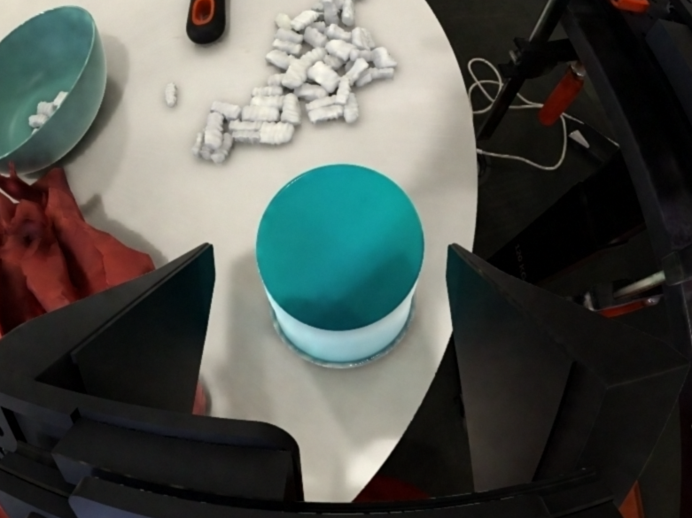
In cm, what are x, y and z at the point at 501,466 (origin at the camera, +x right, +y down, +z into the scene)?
(3.5, 4.8, 7.8)

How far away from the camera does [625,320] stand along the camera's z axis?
979 mm

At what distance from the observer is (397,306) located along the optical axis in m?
0.137

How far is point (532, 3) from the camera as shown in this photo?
129.3 centimetres

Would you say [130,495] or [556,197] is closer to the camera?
[130,495]

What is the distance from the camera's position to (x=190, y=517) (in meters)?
0.031

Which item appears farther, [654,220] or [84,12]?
[84,12]

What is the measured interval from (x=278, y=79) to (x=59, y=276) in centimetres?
21.7

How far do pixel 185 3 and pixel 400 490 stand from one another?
0.854 meters

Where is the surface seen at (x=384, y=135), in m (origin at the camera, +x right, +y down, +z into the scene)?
(0.029, -0.091, 0.285)

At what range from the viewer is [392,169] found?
0.913 ft

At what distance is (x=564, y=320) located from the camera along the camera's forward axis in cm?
6.8

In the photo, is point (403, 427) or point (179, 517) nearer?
point (179, 517)

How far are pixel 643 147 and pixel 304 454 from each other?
0.286 m

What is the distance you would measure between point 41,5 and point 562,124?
1.399 meters

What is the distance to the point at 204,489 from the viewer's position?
0.036m

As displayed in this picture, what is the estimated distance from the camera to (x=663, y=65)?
0.628ft
